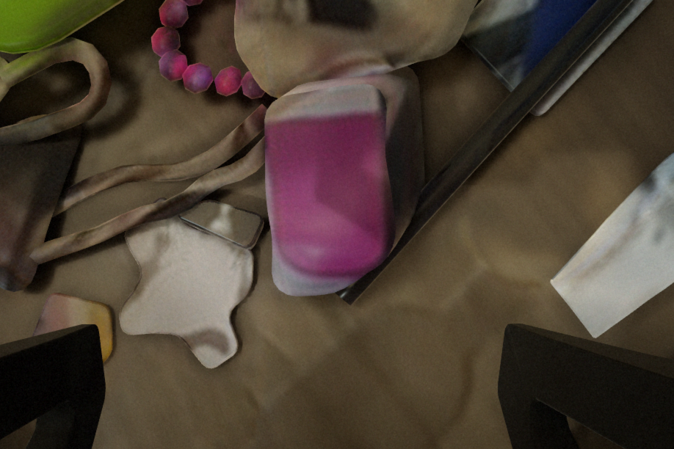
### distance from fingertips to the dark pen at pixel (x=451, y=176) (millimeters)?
99 mm.

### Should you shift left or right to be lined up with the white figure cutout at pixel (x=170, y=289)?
Left.

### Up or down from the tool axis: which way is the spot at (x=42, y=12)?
Up.

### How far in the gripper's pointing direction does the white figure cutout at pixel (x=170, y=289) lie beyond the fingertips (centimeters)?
8.2 cm.

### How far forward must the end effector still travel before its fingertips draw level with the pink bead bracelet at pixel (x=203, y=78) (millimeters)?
95 mm.

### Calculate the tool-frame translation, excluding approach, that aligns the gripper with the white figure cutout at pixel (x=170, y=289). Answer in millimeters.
Left by 40 mm, down by 25 mm.

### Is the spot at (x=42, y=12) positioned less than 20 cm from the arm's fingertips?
Yes.

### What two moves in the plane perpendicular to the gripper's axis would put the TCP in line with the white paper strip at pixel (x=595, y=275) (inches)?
Right by 3.6 in, down by 0.9 in.

